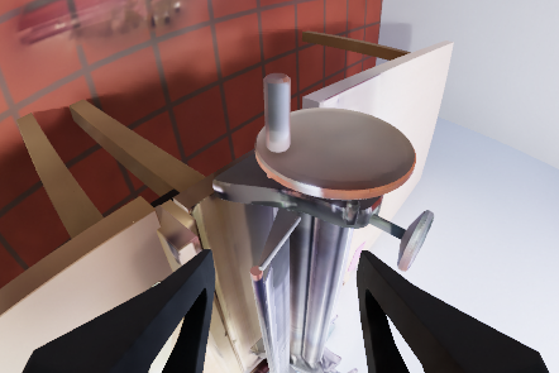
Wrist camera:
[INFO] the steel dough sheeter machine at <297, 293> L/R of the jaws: Right
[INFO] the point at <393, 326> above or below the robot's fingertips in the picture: Below
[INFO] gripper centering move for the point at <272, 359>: Left 0.021 metres; down 0.297 metres
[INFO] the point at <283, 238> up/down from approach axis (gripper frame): Down 0.097 metres
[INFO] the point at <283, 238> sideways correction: Left 0.003 metres
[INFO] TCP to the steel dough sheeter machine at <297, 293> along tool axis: 0.243 metres
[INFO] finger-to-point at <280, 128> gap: 0.175 metres
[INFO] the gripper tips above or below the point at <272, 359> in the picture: Above
